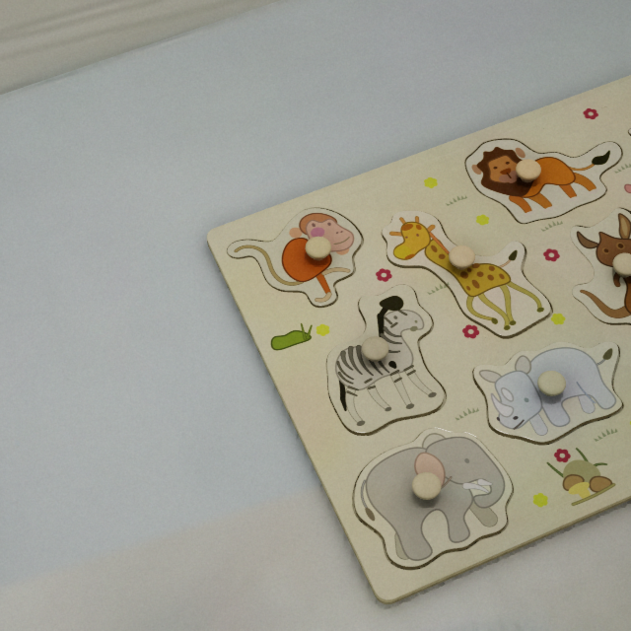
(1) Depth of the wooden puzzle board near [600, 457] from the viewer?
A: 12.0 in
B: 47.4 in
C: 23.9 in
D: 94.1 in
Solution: C
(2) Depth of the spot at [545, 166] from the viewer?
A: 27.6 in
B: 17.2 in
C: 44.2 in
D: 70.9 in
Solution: A
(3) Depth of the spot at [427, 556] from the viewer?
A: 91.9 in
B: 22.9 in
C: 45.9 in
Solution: B
